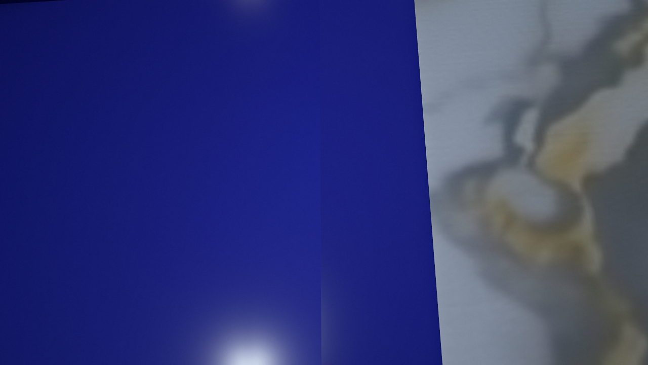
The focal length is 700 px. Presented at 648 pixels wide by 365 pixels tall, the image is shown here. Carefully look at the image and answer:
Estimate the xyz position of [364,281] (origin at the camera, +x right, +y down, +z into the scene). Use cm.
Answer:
(0.5, 1.2, 8.6)

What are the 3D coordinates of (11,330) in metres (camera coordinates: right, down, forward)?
(-0.131, 0.062, 0.292)

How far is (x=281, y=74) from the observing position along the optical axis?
0.341 m

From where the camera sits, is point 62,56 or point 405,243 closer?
point 405,243

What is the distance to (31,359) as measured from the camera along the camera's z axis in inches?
11.27

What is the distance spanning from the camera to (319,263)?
29.7 cm

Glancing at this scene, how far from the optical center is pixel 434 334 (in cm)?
8.2

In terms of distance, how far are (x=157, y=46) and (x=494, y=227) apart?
18.9 centimetres

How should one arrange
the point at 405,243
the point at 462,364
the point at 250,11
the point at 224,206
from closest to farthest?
the point at 405,243, the point at 462,364, the point at 224,206, the point at 250,11

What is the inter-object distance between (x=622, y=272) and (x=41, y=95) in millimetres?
285

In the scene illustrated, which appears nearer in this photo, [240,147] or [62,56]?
[240,147]

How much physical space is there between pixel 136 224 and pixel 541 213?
0.597ft

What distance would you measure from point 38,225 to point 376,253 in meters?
0.264

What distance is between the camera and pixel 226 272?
298 mm

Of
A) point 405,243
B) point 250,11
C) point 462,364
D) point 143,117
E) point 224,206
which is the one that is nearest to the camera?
point 405,243

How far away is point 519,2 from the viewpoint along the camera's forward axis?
0.367m

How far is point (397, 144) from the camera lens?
0.306ft

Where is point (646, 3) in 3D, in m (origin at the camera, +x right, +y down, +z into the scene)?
(0.168, -0.093, 0.362)

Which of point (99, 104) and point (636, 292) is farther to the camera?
point (99, 104)

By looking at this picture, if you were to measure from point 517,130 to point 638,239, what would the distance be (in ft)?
0.240

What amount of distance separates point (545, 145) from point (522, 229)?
1.80 inches

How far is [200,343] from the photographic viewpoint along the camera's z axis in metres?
0.285

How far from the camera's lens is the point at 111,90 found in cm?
34.4
